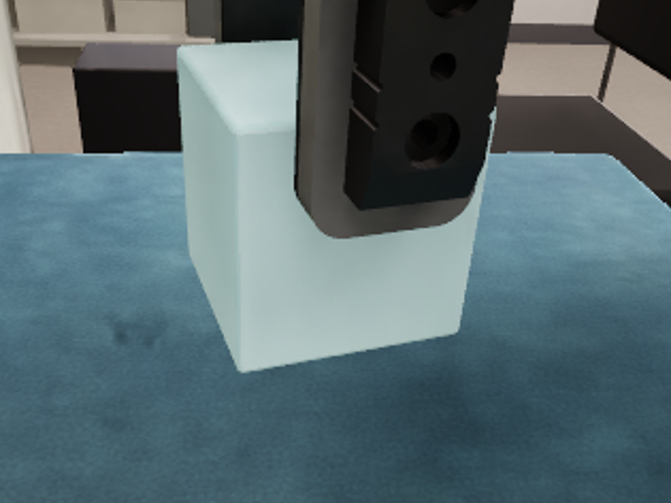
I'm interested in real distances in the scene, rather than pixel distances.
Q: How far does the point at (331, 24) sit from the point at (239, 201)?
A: 2.5 centimeters
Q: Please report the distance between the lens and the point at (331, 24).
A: 8.1 centimeters
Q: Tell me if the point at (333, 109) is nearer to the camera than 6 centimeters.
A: no
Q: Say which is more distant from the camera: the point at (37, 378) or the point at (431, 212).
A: the point at (37, 378)
